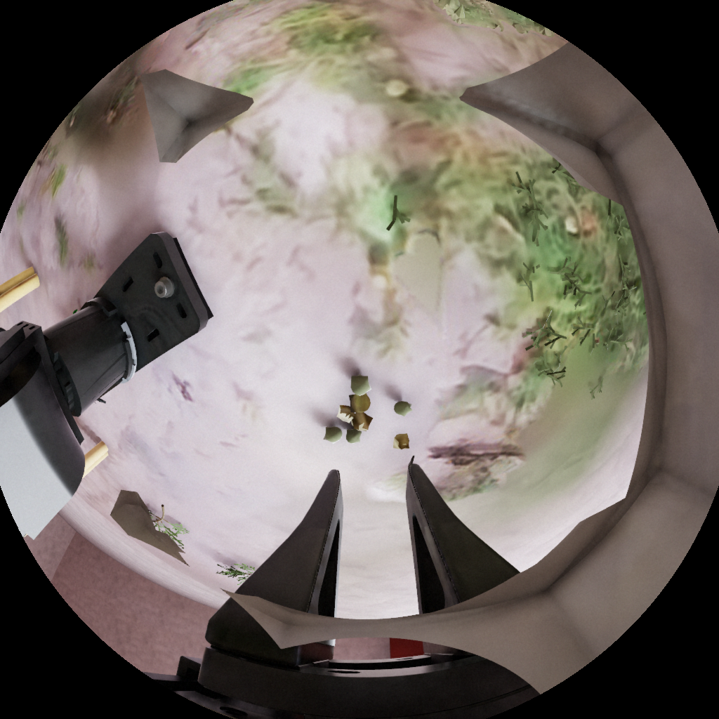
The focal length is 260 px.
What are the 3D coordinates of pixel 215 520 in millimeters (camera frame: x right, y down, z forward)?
(-217, 243, 303)

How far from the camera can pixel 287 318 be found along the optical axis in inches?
6.36

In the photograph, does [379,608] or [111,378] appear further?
[379,608]

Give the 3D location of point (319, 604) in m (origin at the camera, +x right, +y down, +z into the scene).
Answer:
(-0.014, 0.086, 0.063)

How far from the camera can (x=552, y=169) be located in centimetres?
10.6

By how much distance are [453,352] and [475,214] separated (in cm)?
9.1

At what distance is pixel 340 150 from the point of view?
114mm

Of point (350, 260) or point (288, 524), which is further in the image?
point (288, 524)

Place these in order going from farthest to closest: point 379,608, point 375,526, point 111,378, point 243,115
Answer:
point 379,608, point 375,526, point 111,378, point 243,115

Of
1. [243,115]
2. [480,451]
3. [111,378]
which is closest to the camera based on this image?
[243,115]

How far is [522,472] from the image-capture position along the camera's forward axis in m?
0.239

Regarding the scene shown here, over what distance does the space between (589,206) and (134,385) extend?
1.372ft

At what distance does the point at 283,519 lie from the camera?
0.281m

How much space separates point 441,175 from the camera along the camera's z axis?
0.392 feet

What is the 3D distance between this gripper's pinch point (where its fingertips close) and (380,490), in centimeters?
16.8

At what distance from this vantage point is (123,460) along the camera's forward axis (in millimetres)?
255

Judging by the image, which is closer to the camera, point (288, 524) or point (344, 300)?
point (344, 300)

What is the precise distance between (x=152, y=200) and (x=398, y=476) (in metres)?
0.309

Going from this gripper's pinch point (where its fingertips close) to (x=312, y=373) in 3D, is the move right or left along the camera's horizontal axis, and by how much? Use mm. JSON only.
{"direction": "left", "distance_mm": 38}

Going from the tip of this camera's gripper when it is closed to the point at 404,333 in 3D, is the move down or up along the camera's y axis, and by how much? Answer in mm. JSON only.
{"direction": "up", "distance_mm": 64}

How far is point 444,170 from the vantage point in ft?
0.387

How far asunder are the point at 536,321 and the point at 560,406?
10.2 centimetres

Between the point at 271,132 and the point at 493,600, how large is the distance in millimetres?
186

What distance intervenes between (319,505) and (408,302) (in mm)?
124

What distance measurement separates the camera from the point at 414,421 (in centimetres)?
19.9

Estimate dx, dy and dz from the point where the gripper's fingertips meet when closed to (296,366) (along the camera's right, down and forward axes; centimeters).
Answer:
(-4.9, -4.3, 7.8)

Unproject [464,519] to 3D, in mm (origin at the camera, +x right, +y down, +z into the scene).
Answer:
(138, 210, 281)
